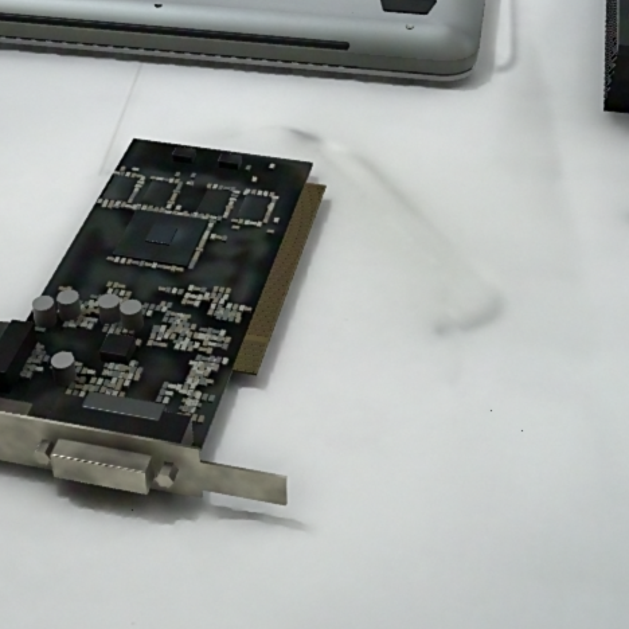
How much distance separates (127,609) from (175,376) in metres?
0.071

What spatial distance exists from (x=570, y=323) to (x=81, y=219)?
15.5 cm

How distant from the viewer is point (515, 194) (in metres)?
0.418

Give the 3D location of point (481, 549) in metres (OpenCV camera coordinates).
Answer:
(0.040, 0.056, 0.312)

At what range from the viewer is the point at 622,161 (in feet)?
1.416

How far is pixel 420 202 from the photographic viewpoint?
1.359 feet

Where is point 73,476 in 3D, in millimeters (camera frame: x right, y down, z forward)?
(-59, 40, 316)

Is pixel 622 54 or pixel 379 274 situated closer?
pixel 379 274

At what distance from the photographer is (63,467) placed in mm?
314

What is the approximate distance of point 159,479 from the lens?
12.29 inches

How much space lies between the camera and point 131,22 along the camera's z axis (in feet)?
1.546

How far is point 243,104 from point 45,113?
7.1cm

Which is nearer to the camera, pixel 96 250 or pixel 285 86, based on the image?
pixel 96 250

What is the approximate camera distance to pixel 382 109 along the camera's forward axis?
0.455 metres

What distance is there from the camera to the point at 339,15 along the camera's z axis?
0.467 metres

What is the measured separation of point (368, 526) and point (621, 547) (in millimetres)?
61

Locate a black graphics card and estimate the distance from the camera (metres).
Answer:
(199,231), 0.391 metres

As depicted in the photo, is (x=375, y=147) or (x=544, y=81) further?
(x=544, y=81)
